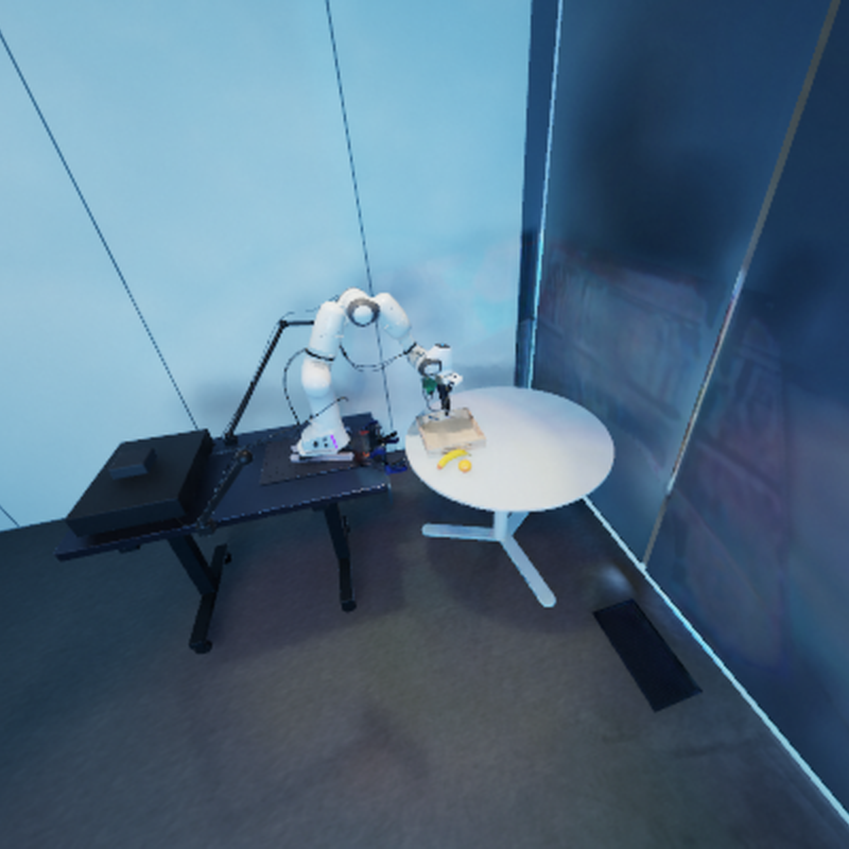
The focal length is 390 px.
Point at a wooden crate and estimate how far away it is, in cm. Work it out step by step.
Pixel: (442, 442)
Edge pixels: (420, 438), (478, 426)
Span in the image = √((478 - 420)² + (438 - 426)²) = 59 px
Physical span ≈ 29.2 cm
Depth = focal length × physical span / span in the image = 390 × 29.2 / 59 = 193.0 cm
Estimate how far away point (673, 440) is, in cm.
173.4
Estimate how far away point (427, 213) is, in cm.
226.1
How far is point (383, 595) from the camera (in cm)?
206.4
